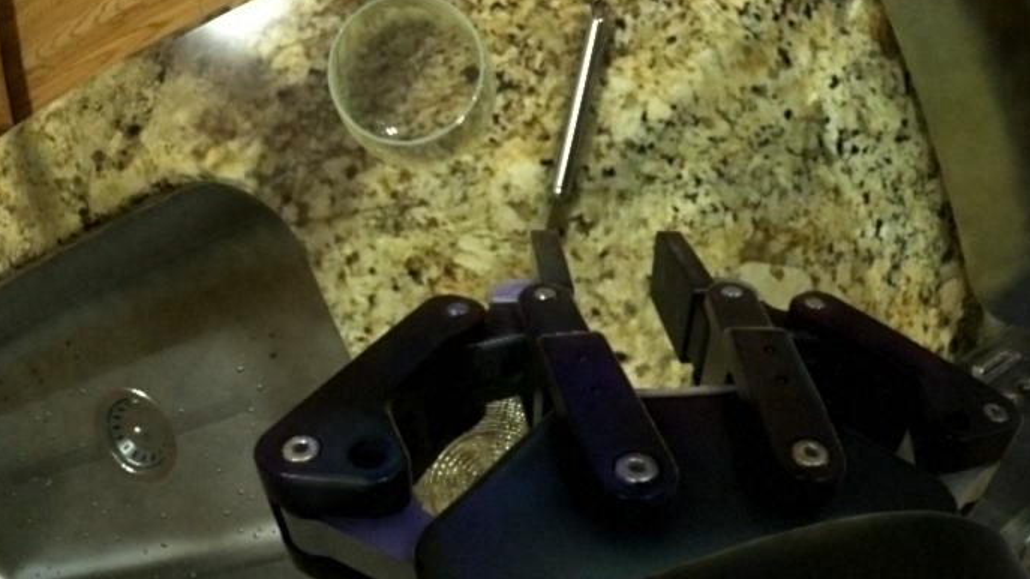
**how wide would u say the clear drinking glass at 434,86 is
Measure in cm. A rough figure will do.**
7 centimetres

**How far is the clear drinking glass at 434,86 away from the metal wire skimmer spoon at 583,75? Measure in cm. A rough figure will do.**
~9 centimetres

**Where along the depth axis is the metal wire skimmer spoon at 583,75, counting from the camera? Measure in cm. A rough figure will do.**
It's 34 centimetres away.

